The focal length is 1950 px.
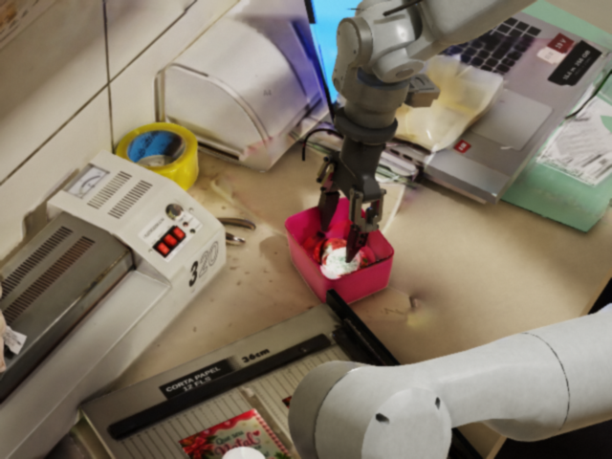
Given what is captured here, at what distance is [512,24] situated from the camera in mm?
2781

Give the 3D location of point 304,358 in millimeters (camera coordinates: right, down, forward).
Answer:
(-2, 153, 2313)

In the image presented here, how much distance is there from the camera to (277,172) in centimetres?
261.2

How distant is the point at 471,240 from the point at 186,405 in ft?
1.584

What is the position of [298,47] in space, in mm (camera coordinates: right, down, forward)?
(-10, -246, 2629)

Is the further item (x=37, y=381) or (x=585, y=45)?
(x=585, y=45)

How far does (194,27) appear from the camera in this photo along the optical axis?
266.1cm

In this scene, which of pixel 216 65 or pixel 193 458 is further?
pixel 216 65

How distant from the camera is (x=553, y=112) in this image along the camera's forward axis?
2639mm

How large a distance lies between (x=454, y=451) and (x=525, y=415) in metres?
0.676

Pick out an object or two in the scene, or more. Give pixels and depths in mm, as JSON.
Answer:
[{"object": "round disc", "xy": [319, 251], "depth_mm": 2462}]

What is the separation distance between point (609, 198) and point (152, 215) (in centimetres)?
61.9

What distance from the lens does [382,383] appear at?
145.0 centimetres

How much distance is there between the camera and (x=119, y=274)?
234.9cm

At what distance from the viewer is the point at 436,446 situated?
145.8cm

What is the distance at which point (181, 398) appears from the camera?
7.397ft

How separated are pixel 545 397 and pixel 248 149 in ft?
3.699

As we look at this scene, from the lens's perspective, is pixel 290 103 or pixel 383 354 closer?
pixel 383 354
